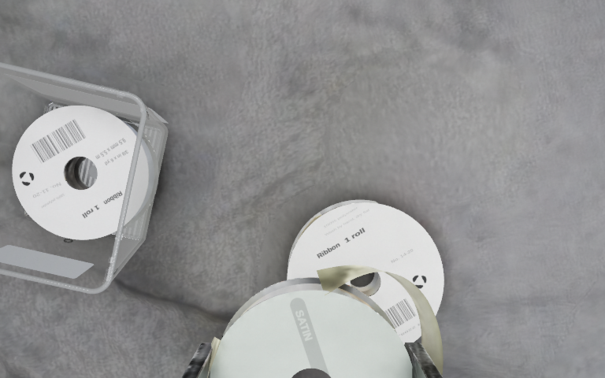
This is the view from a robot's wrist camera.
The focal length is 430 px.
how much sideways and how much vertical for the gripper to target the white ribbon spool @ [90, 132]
Move the gripper 13.0 cm left and 10.5 cm up.
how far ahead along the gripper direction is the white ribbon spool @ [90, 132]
7.1 cm or so.
